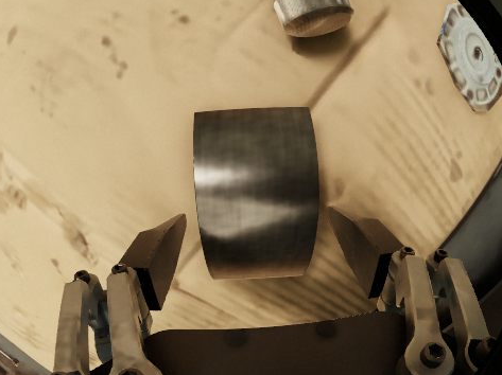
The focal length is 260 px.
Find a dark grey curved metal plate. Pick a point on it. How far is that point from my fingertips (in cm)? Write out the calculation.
Where the fingertips would meet: at (257, 211), depth ≈ 14.1 cm
Dark grey curved metal plate: at (246, 215), depth ≈ 13.1 cm
Ahead = object depth - fingertip depth = 13.1 - 14.1 = -1.0 cm
Right of the fingertips ≈ -0.6 cm
Down from the fingertips ≈ 0.2 cm
Total distance = √(ahead² + right² + down²) = √((-1.0)² + (-0.6)² + 0.2²) = 1.2 cm
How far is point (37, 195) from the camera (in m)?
0.16
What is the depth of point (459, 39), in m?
0.10
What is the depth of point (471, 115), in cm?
12.2
